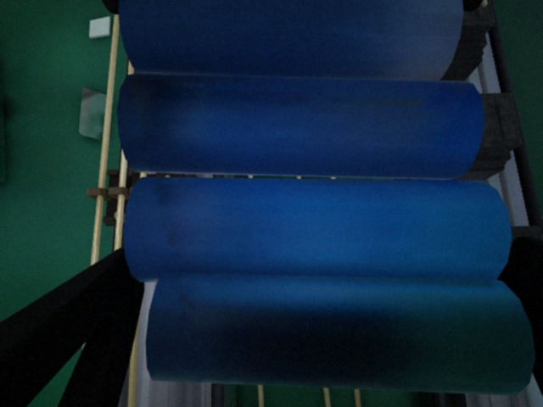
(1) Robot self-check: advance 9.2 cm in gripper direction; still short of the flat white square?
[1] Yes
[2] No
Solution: [1]
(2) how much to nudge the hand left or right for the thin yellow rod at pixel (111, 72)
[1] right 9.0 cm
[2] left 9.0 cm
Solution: [2]
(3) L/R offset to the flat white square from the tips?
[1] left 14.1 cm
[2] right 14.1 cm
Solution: [1]
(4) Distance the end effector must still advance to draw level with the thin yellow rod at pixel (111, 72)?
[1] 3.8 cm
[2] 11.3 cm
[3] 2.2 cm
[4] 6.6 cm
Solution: [2]
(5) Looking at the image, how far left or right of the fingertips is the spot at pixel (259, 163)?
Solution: left 1.5 cm
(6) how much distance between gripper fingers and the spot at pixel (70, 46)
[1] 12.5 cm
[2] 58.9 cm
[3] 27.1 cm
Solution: [3]
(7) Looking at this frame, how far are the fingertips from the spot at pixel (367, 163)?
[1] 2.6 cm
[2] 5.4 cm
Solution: [1]
